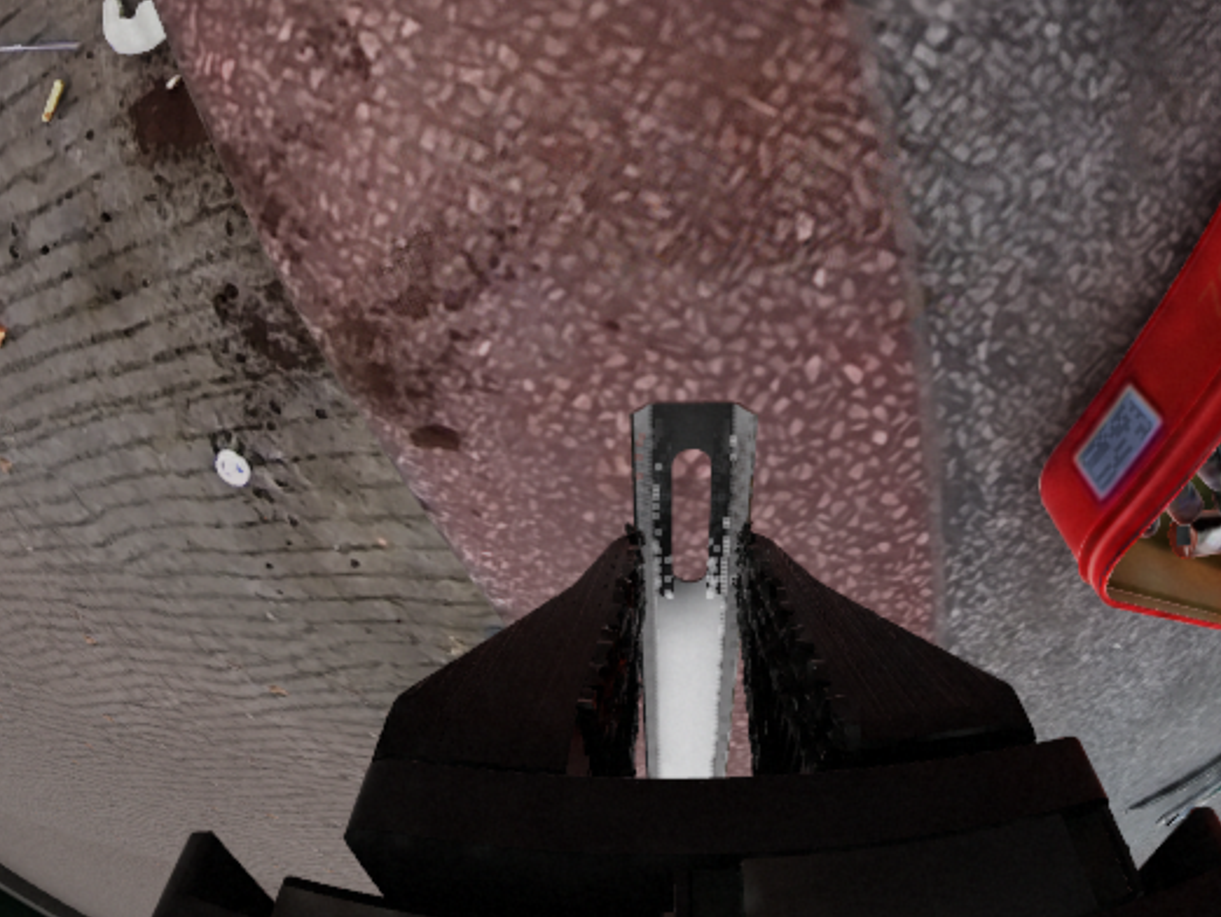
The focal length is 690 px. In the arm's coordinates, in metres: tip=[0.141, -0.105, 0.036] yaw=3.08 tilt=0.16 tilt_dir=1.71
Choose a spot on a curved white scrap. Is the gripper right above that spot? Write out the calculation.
Curved white scrap: pixel (132, 33)
Spot straight below the gripper: (673, 338)
Offset right in the image ≈ -0.305 m
Offset up in the image ≈ 0.124 m
Image right, in the arm's axes = (cos(yaw), sin(yaw)) = (cos(3.08), sin(3.08)) = (-0.998, 0.062)
Image up, in the arm's axes = (-sin(yaw), cos(yaw)) = (-0.062, -0.998)
Move = offset right · image right + offset up · image up = -0.305 · (-0.998, 0.062) + 0.124 · (-0.062, -0.998) = (0.297, -0.143) m
Goal = tip + move = (0.141, -0.105) + (0.297, -0.143) = (0.438, -0.248) m
Length of the move = √(0.297² + (-0.143)²) = 0.330 m
Lined up (within 0.02 m)? 0.330 ≥ 0.02, so no
